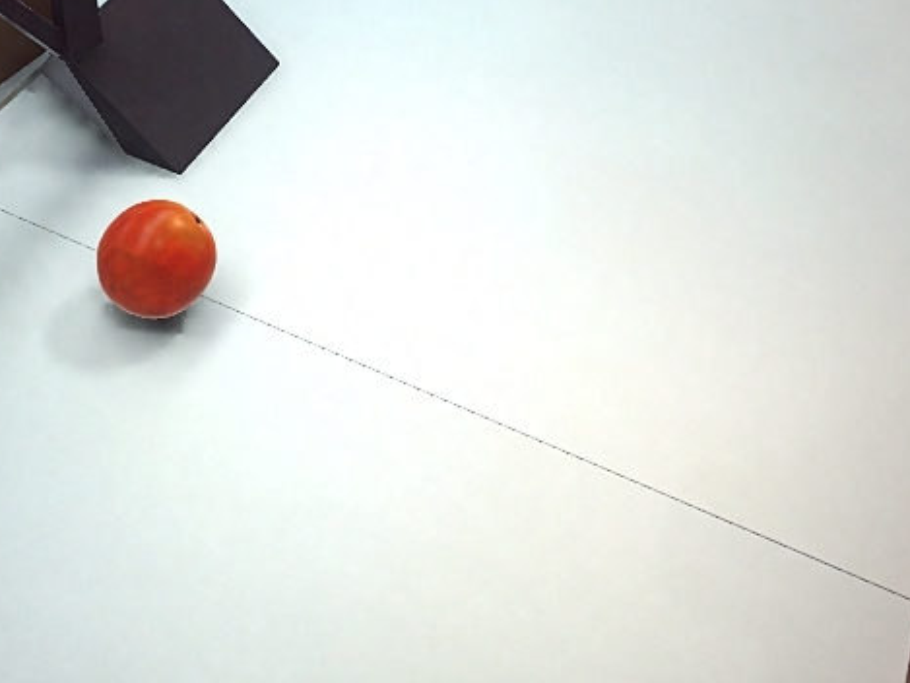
**Compare the stand near column 146, row 47 with the red fruit near column 163, row 264: which one is closer to the camera?**
the red fruit

**Before the grasp: does the red fruit near column 163, row 264 fit within a 3.5 cm grip aperture? Yes or no?**
no

